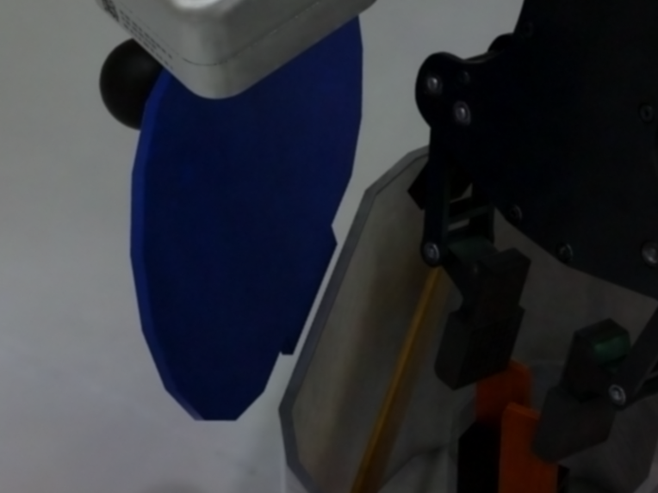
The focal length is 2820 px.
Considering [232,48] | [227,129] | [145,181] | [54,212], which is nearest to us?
[232,48]

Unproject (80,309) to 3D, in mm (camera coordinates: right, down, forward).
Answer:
(-74, 19, 844)

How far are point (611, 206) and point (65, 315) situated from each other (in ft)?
0.911

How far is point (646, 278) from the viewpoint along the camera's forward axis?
601 millimetres

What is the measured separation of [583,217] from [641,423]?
154 millimetres

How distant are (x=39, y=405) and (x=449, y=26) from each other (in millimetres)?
212

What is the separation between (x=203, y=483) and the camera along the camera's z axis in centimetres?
79.3

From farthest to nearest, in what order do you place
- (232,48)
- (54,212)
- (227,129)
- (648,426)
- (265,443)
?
(54,212)
(265,443)
(648,426)
(227,129)
(232,48)

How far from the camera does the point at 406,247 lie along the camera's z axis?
73.2 cm

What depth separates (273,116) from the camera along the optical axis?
2.154 feet

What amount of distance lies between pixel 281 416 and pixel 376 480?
52 mm

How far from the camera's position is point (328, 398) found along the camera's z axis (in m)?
0.693

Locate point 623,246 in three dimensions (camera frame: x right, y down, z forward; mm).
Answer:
(63, 0, 604)

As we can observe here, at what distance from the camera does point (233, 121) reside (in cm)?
63.5

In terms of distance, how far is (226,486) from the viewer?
792 millimetres

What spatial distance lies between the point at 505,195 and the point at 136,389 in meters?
0.221

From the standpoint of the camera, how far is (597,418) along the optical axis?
644 millimetres

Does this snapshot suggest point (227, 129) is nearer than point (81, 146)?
Yes

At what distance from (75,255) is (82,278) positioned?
1.0cm

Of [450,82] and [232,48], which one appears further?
[450,82]

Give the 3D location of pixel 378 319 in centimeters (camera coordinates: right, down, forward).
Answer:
(1.3, 1.9, 73.7)

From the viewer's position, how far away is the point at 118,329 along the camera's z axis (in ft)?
2.747

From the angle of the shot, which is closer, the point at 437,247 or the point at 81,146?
the point at 437,247
